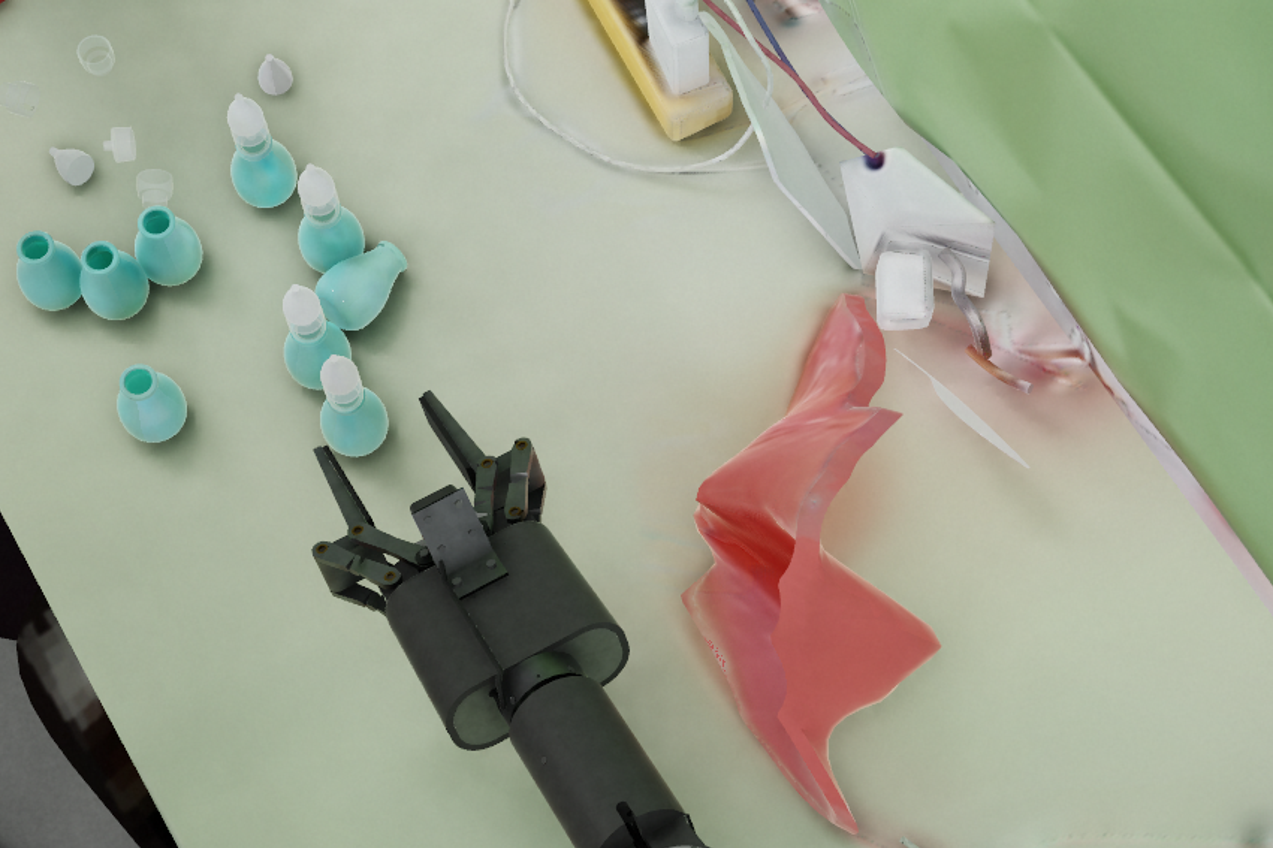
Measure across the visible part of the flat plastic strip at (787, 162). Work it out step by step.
True span ≈ 16.5 cm
Opposite edges: (698, 16), (852, 267)
Span in the image = √((852 − 698)² + (267 − 16)²) = 294 px
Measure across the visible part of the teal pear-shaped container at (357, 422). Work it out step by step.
True span ≈ 3.7 cm
Opposite edges: (323, 434), (387, 412)
Span in the image = √((387 − 323)² + (434 − 412)²) = 68 px
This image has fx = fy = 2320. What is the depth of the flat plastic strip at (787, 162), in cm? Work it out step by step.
Depth = focal length × true span ÷ span in the image = 2320 × 16.5 ÷ 294 = 130.2 cm
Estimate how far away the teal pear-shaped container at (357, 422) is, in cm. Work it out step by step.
Depth = focal length × true span ÷ span in the image = 2320 × 3.7 ÷ 68 = 126.2 cm
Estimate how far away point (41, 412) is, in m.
1.295
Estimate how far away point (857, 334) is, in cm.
127.1
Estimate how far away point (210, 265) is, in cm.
132.6
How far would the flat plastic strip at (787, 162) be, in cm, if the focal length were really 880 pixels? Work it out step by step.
Depth = focal length × true span ÷ span in the image = 880 × 16.5 ÷ 294 = 49.4 cm
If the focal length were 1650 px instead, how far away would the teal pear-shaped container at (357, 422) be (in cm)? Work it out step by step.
Depth = focal length × true span ÷ span in the image = 1650 × 3.7 ÷ 68 = 89.8 cm
